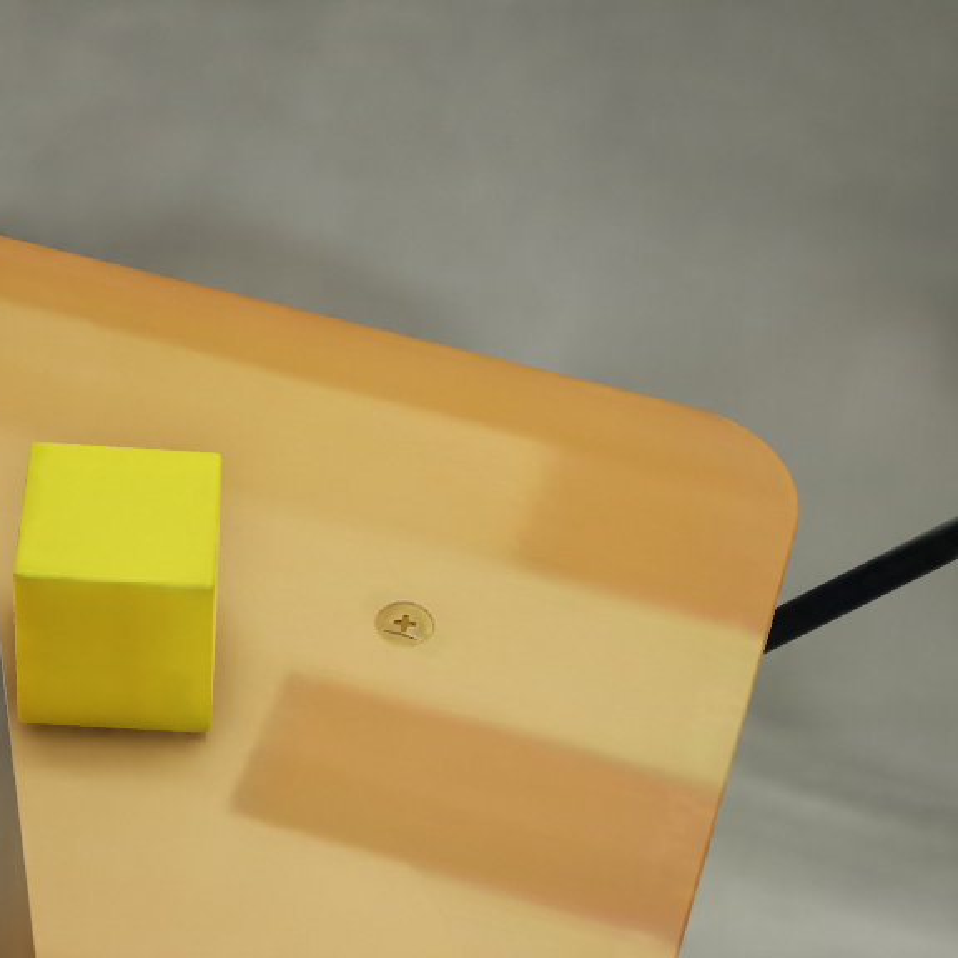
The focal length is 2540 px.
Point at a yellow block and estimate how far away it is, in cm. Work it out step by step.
Location: (113, 534)
Endpoints: (108, 726), (122, 447)
Span in pixels = √((122 − 108)² + (726 − 447)²) = 279 px
Real span ≈ 4.1 cm
Distance = focal length × real span / span in pixels = 2540 × 4.1 / 279 = 37.3 cm
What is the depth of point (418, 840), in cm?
36.3
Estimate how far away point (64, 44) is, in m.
1.459
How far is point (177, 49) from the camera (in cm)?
146.0
